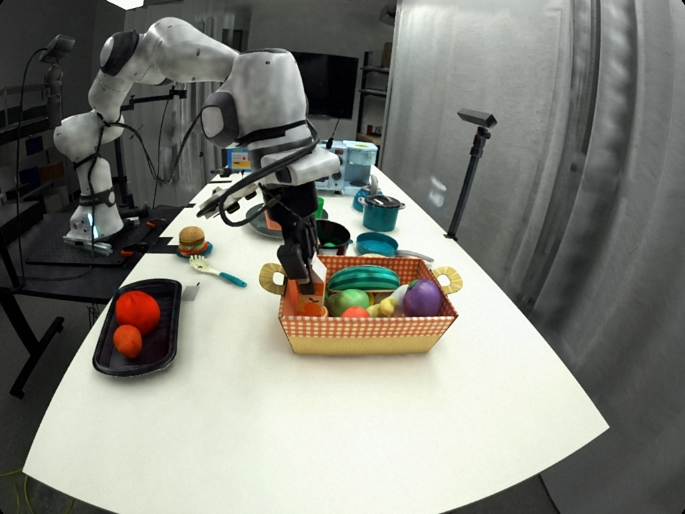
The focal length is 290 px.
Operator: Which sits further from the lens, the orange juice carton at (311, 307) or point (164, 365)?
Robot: Of the pair point (164, 365) and the orange juice carton at (311, 307), the one farther out is the orange juice carton at (311, 307).
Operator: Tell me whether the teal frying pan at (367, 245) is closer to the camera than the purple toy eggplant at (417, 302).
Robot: No
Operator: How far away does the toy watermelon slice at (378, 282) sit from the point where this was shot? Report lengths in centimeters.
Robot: The depth of the toy watermelon slice at (378, 282) is 49.9 cm.
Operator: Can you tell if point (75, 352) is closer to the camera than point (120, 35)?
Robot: No
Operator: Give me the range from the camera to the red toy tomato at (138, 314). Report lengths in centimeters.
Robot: Looking through the camera, the red toy tomato at (138, 314) is about 38.9 cm away.
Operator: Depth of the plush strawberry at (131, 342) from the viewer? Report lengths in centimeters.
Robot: From where the picture was taken, the plush strawberry at (131, 342) is about 35.4 cm away.
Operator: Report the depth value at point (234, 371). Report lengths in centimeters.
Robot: The depth of point (234, 371) is 39.6 cm.
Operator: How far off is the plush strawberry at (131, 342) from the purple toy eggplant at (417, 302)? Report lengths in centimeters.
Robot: The Euclidean distance from the purple toy eggplant at (417, 302) to the plush strawberry at (131, 342) measures 44.4 cm.
